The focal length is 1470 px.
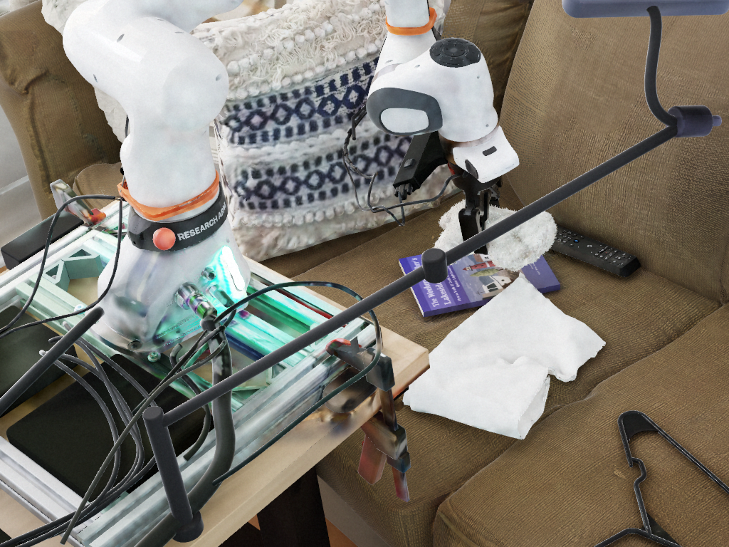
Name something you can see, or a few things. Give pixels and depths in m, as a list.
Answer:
- white towel [497,346]: 2.191 m
- remote control [586,244]: 2.398 m
- black clothes hanger [633,418]: 2.059 m

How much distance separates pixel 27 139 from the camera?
2738 mm

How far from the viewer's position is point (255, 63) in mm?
2242

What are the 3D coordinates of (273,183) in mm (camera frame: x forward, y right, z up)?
(2375, -148, 146)

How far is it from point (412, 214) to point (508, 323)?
1.328ft

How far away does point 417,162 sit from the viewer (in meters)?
2.14

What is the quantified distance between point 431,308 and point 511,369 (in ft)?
0.72

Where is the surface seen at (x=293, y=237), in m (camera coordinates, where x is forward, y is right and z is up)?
(2.425, -0.117, 0.059)

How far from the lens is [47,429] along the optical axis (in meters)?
1.74

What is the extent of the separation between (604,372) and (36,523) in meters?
0.90

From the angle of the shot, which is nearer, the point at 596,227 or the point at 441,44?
the point at 441,44

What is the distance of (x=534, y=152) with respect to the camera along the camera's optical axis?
2.41m

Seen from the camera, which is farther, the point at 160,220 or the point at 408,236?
the point at 408,236

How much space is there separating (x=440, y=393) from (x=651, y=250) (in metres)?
0.47

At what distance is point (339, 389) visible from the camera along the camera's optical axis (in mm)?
1653

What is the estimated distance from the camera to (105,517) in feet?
5.38

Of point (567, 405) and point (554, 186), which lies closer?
point (567, 405)

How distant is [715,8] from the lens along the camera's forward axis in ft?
4.98
